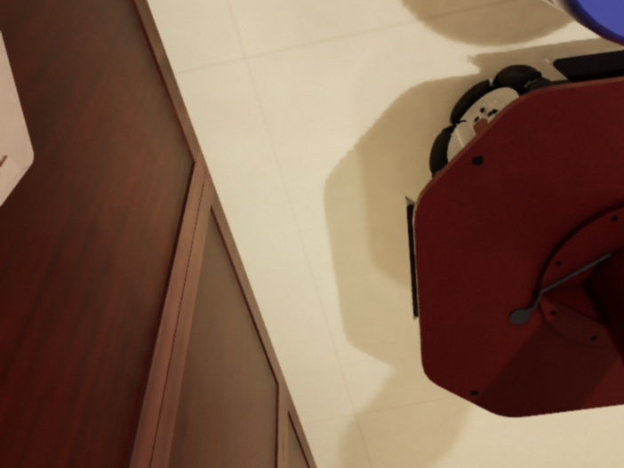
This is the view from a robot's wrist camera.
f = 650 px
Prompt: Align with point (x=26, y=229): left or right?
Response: For point (x=26, y=229), it's left.

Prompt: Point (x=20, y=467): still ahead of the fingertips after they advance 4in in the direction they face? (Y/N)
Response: Y

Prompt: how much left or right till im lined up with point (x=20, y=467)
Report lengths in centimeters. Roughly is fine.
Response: Looks like 20cm to the left.

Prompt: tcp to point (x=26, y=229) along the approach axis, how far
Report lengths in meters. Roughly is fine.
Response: About 0.28m.

